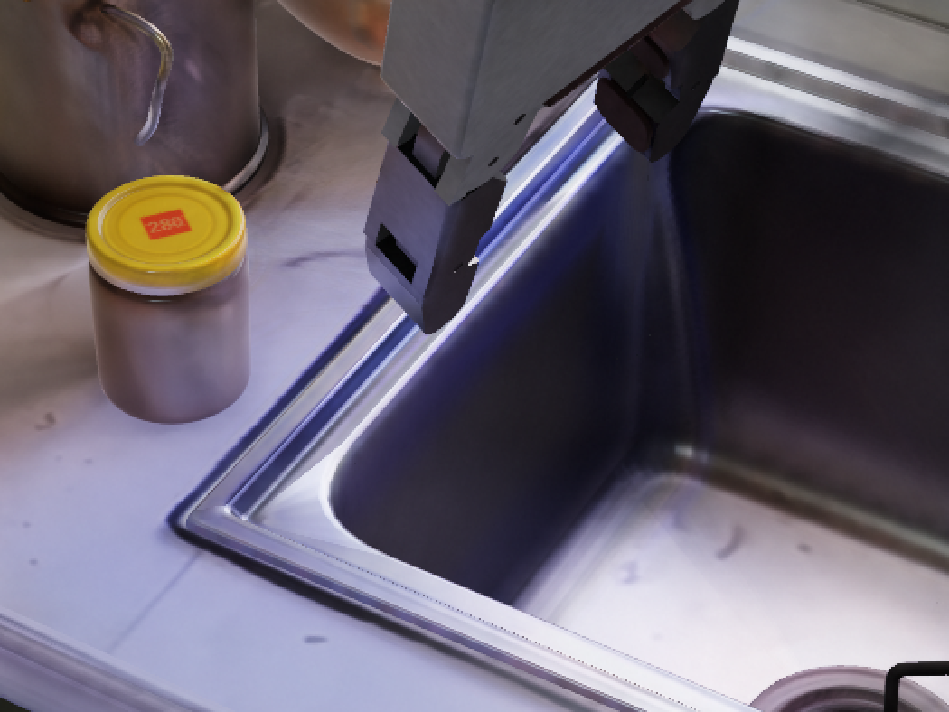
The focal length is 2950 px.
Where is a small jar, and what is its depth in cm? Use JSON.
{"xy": [170, 353], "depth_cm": 122.2}
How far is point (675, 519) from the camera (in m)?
1.515
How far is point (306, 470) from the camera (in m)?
1.235
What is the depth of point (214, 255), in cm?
120.2
